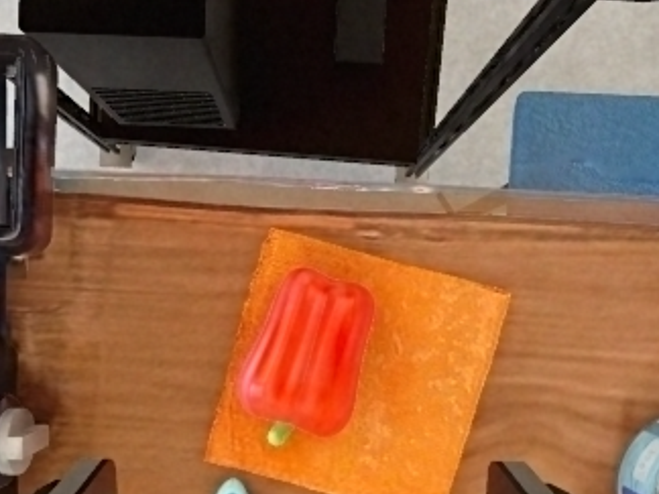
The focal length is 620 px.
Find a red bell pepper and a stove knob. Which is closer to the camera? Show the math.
Red bell pepper: pixel (297, 340), depth ≈ 22.9 cm
Stove knob: pixel (19, 434), depth ≈ 25.4 cm
Depths: 22.9 < 25.4
Closer to the camera: red bell pepper
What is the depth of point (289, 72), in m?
0.804
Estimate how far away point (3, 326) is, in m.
0.272
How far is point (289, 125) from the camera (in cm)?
80.9
